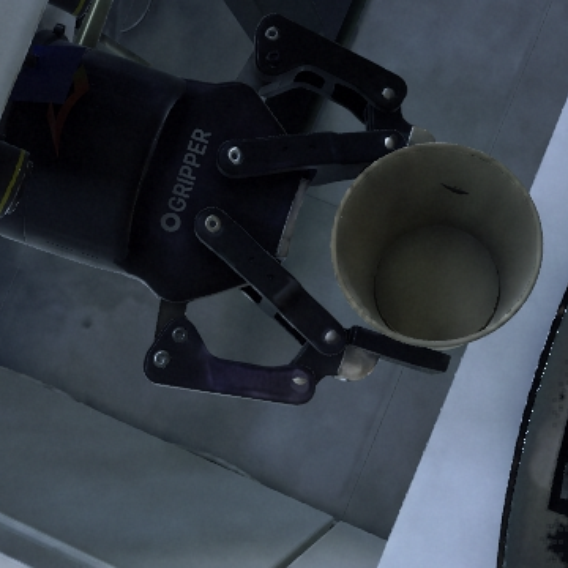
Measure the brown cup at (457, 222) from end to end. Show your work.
Physical span ≈ 7.1 cm
Endpoints: (362, 318), (510, 170)
Span in the image = √((510 - 362)² + (318 - 170)²) = 209 px
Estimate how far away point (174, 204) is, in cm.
33.5
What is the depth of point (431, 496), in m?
0.483
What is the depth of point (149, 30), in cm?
145.0
